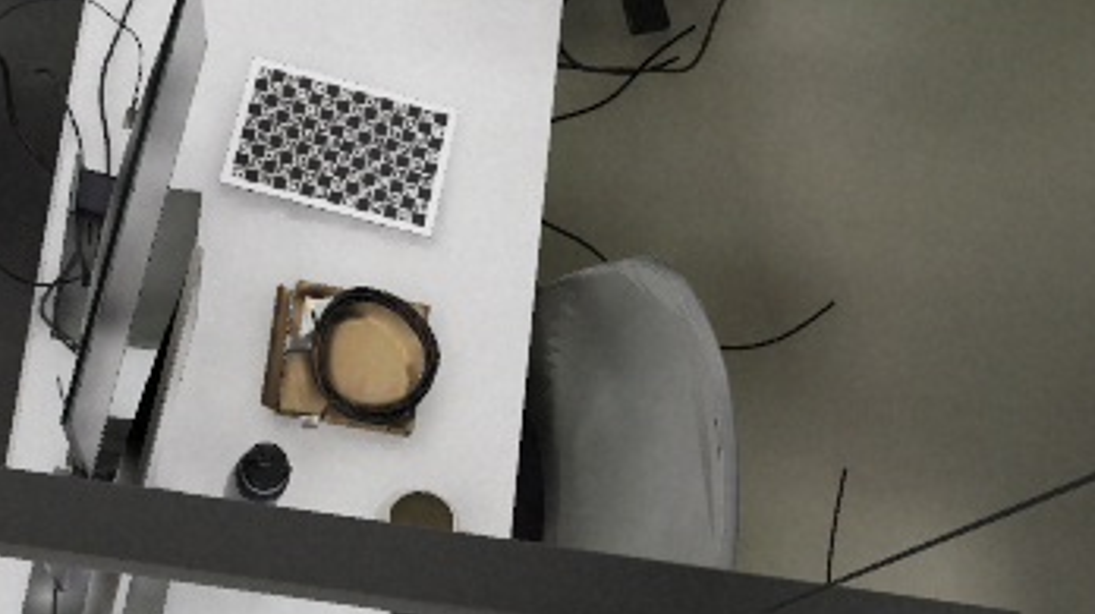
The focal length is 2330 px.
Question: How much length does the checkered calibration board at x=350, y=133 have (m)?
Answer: 0.30

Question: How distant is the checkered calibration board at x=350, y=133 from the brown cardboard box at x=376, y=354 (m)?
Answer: 0.32

